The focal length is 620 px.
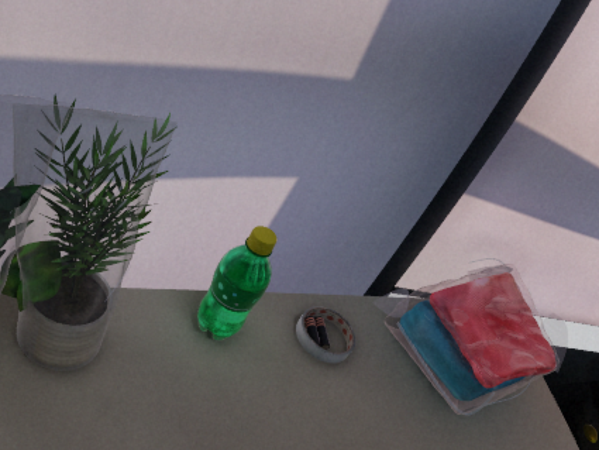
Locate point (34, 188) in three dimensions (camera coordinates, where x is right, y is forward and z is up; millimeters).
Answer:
(-215, 476, 34)

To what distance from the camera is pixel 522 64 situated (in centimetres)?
104.0

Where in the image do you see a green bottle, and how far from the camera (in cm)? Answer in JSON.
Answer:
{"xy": [234, 298], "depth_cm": 70.7}

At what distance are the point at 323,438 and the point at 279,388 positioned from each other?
0.083 m

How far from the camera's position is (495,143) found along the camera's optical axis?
3.810ft

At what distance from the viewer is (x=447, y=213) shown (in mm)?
1268

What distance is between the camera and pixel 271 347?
2.629ft

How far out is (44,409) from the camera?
0.588m

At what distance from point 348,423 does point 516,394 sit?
0.367 meters

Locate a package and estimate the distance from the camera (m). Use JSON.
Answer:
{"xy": [520, 326], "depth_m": 0.927}

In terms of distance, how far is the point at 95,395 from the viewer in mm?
630

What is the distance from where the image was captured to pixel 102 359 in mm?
670

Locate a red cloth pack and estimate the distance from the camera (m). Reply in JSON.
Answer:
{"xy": [477, 322], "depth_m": 0.879}

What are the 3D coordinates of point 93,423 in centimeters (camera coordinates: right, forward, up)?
(-21.4, 60.3, -21.0)

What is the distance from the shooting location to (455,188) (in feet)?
3.999
